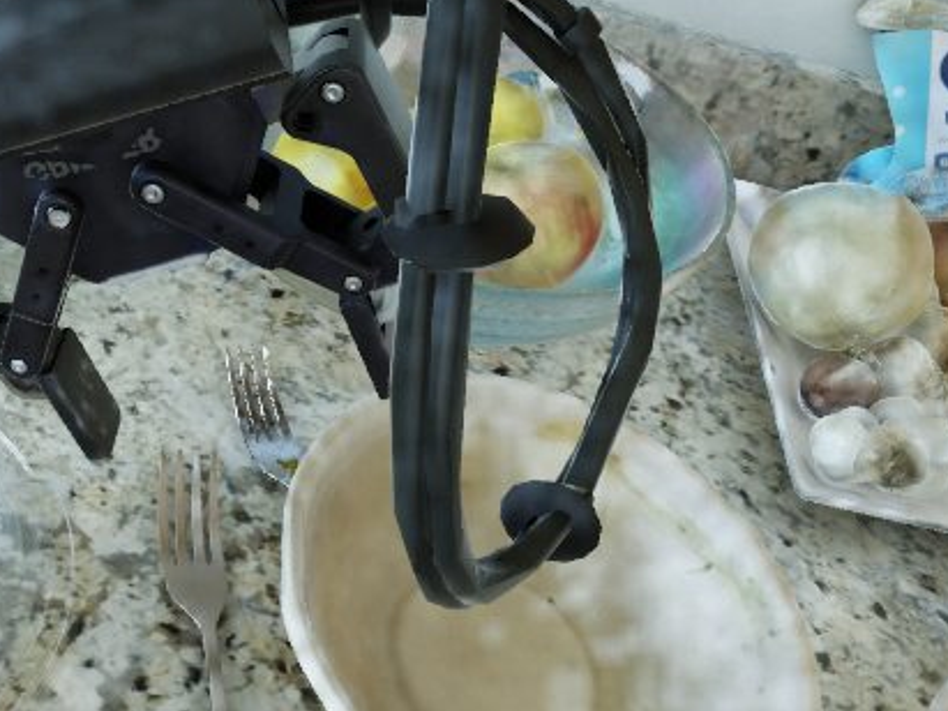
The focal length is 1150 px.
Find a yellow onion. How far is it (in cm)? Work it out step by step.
Location: (803, 278)
Opposite edges: (816, 348), (864, 184)
Size in the image = sqrt((864 - 816)**2 + (348 - 184)**2) = 171 px
Real size ~ 8.8 cm
Depth = focal length * real size / size in the image = 1150 * 8.8 / 171 = 59.2 cm
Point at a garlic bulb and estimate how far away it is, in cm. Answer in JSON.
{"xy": [923, 458], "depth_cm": 53.6}
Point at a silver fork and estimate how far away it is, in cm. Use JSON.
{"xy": [275, 465], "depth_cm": 50.4}
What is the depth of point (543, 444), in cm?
48.8
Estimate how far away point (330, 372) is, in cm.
56.1
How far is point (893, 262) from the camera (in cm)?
57.9
